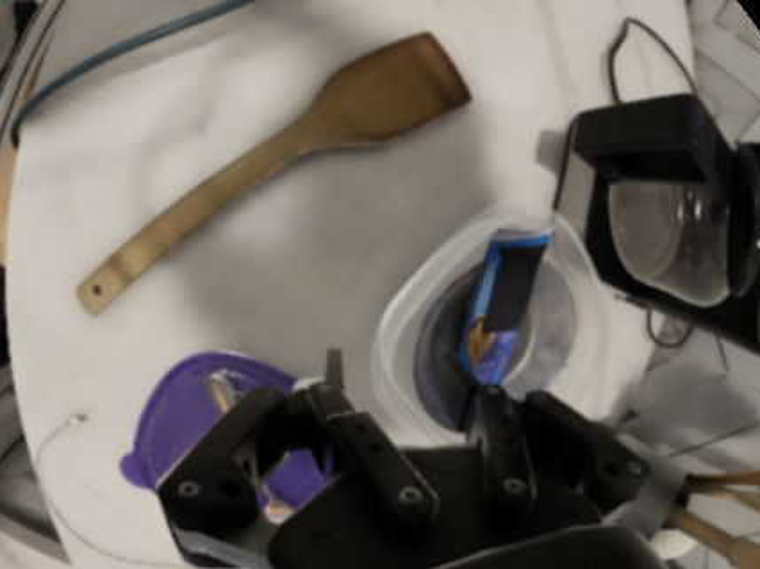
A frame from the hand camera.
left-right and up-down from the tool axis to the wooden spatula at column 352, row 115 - 0.015 m to the left, 0.133 m up
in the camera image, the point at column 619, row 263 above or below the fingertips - Above
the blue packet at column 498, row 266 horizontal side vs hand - Right
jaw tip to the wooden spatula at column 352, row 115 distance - 0.146 m
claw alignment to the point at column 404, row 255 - 0.019 m to the right, 0.045 m up
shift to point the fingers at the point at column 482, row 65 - 0.078 m to the right, 0.186 m up
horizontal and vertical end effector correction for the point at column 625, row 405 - 0.315 m to the right, 0.120 m down
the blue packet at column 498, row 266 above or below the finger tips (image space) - Above
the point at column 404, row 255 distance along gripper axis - 0.070 m
